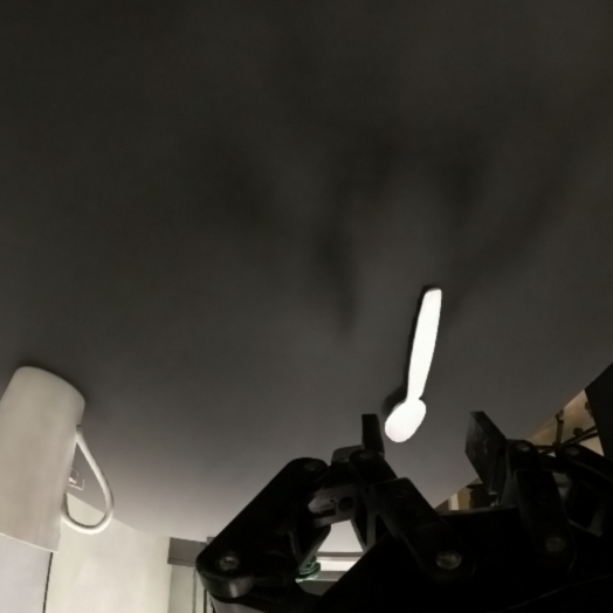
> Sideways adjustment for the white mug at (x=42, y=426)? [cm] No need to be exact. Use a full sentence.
Taken left-right from the claw, the white mug at (x=42, y=426) is located 25 cm to the left.
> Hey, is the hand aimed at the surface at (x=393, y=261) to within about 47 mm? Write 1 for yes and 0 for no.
0
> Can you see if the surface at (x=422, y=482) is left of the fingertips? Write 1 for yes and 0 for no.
0
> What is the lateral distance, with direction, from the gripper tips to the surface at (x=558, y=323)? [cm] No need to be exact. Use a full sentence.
The arm's lateral step to align the jaws with the surface at (x=558, y=323) is 8 cm to the right.
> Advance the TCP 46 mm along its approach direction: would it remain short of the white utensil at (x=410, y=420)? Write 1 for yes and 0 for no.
1
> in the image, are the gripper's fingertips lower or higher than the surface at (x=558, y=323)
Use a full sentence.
The gripper's fingertips are lower in the image.
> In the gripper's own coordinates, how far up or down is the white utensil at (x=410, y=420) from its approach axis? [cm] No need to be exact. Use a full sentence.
The up/down offset of the white utensil at (x=410, y=420) from the tool axis, in the gripper's own frame, is 4 cm down.
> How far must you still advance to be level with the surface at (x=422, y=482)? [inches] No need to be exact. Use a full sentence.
For the fingertips to be even with the surface at (x=422, y=482), the arm must advance 9 in.
